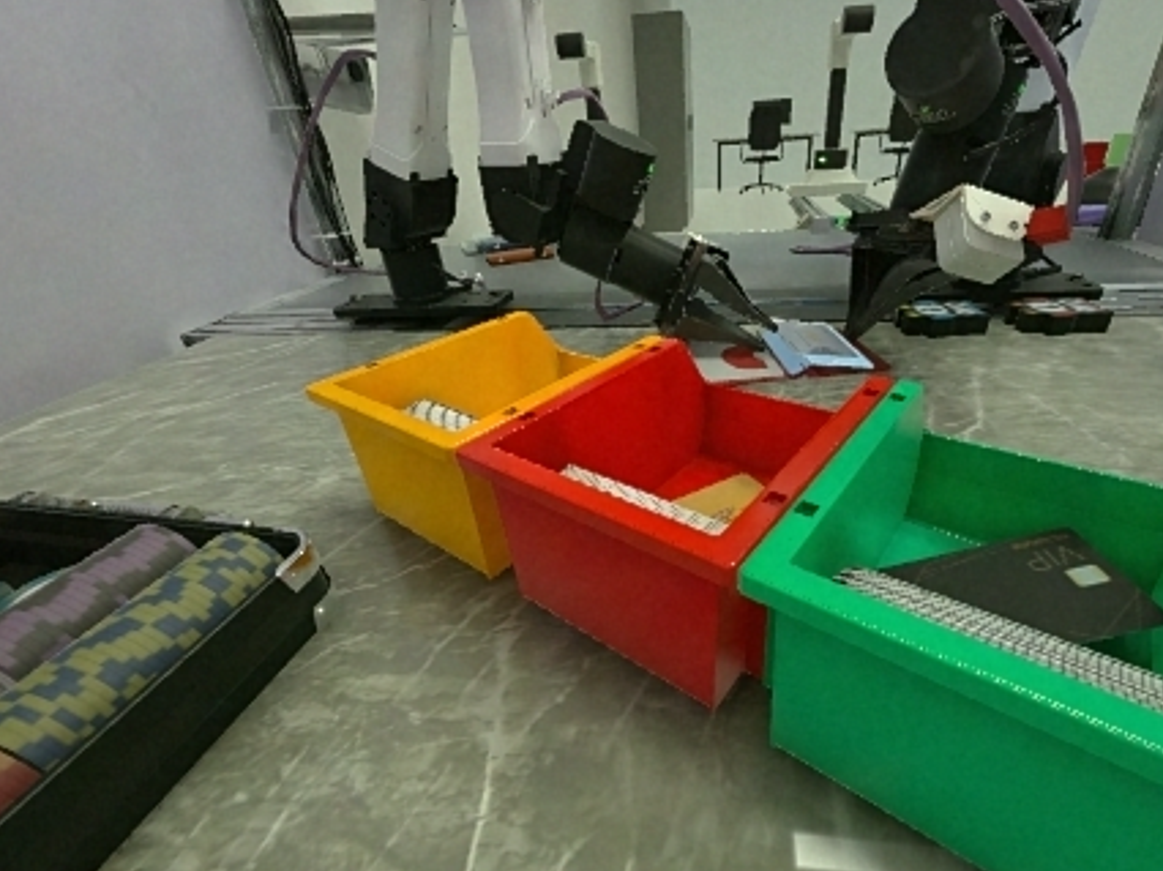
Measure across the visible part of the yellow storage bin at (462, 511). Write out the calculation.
True size ≈ 15.0 cm
Edge pixels: (382, 513), (521, 311)
Apparent size = √((521 - 382)² + (513 - 311)²) = 245 px
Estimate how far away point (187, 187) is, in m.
0.676
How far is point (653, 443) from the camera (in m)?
0.297
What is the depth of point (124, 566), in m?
0.221
